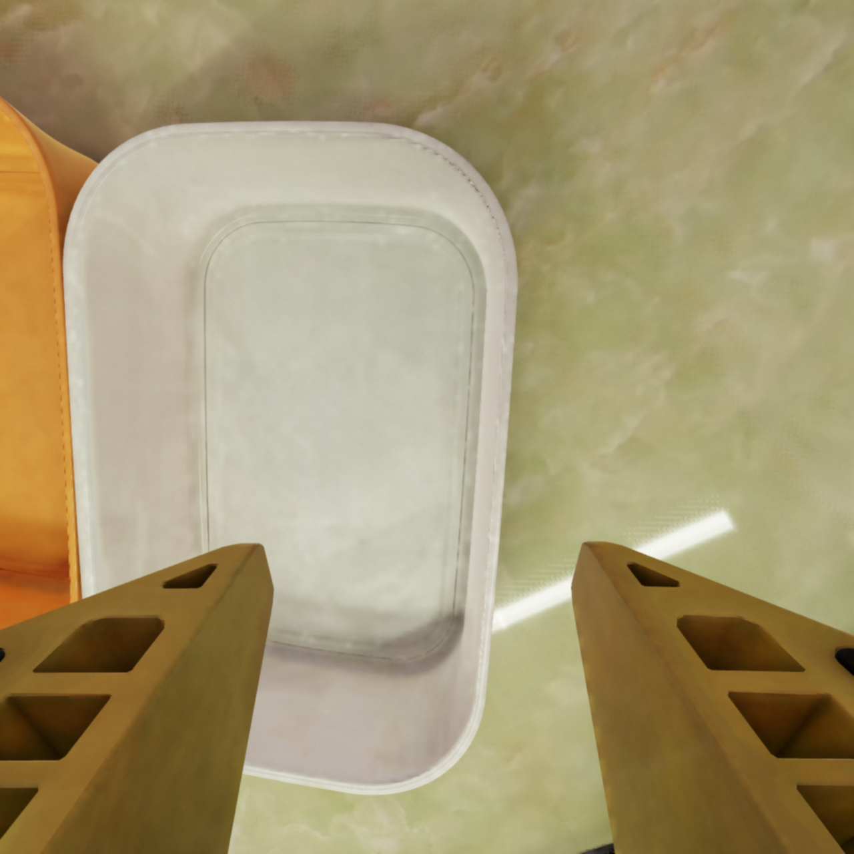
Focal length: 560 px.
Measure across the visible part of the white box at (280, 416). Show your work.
True span ≈ 25.3 cm
Opposite edges: (257, 776), (300, 120)
Span in the image = √((300 − 257)² + (776 − 120)²) = 657 px
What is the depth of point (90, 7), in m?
0.254
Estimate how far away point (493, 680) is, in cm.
27.5
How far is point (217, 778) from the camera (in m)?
0.073
